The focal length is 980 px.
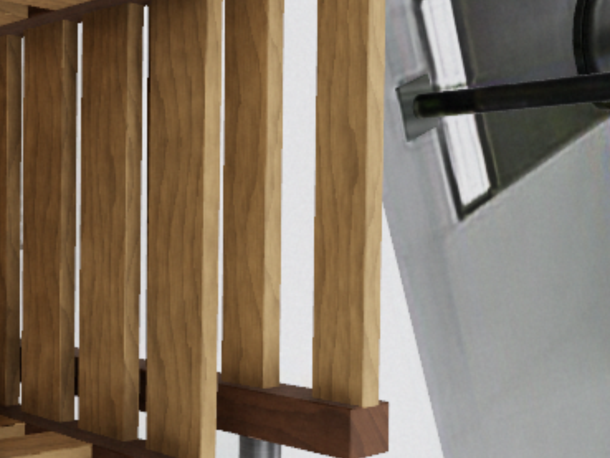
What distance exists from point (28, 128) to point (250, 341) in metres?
0.097

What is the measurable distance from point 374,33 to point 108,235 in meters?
0.088

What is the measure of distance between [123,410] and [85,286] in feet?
0.119

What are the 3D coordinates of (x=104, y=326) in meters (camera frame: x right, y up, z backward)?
(-0.053, -0.026, -0.256)

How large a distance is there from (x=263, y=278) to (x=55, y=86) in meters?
0.086

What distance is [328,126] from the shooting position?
0.228 metres

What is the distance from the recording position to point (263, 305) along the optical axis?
24.2 centimetres

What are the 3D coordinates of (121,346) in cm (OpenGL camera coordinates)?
(-4.8, -3.1, -25.1)

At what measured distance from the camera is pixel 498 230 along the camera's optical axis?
81.13 inches

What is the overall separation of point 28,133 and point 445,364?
1711 millimetres

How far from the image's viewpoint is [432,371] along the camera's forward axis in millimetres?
1898

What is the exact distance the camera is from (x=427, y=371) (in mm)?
1886

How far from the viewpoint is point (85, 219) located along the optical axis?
263 millimetres

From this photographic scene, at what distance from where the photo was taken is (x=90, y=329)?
0.261 m

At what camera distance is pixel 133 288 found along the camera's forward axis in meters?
0.251

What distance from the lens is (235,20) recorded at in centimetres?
24.9

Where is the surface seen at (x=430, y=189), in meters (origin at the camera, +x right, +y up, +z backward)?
(0.239, 0.075, -1.882)

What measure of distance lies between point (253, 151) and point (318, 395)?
0.063 metres
